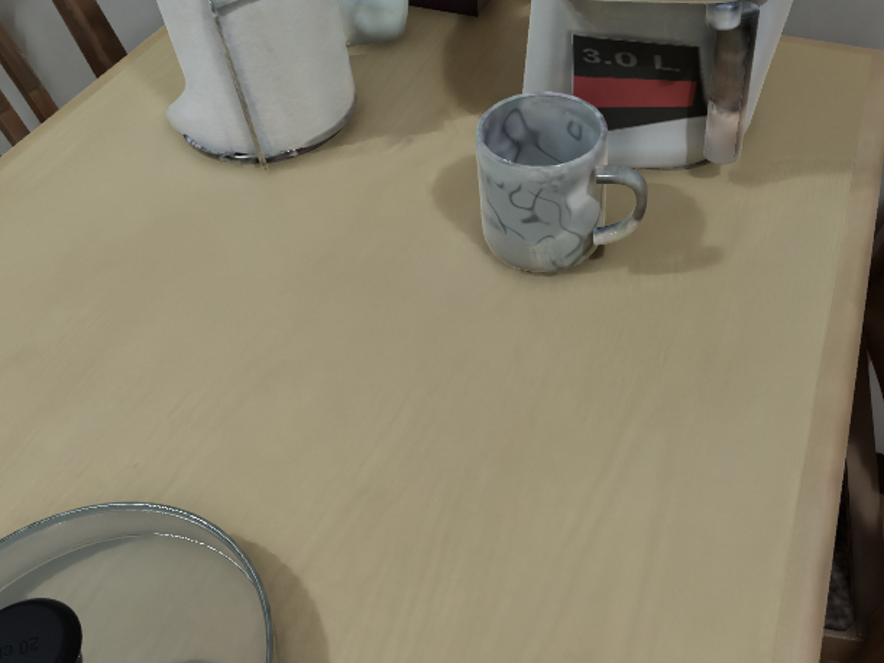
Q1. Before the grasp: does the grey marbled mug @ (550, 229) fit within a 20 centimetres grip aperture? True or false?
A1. True

